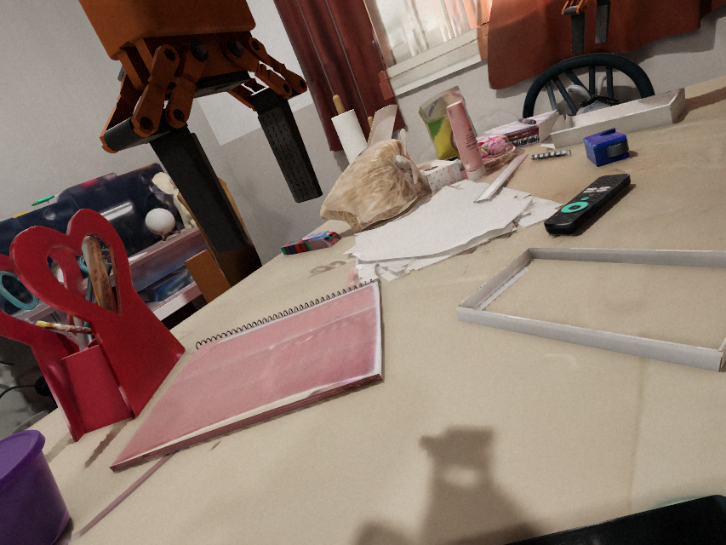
### Checking: how far is the white lid at (657,349) from my camera right now?
It's about 29.3 cm away.

### How far off is the spot at pixel (524,355) from the red heart holder at (112,365)?
roughly 46.5 cm

### Checking: how far is the pink spiral notebook at (191,407) from my camera right now?
The camera is 49.2 cm from the pink spiral notebook at (191,407).

### What's the as-the-crow-flies distance from the chair at (597,58) to the pink spiral notebook at (191,407)?
139.8 cm

### Where along the depth axis is the chair at (597,58), counting from the camera?
Maybe 126.2 cm.

### Guess how far the red heart holder at (112,365) is from the lens.
Its depth is about 53.8 cm.

### Estimate the distance from the camera to the spot at pixel (707,122).
The camera is 69.8 cm from the spot at pixel (707,122).

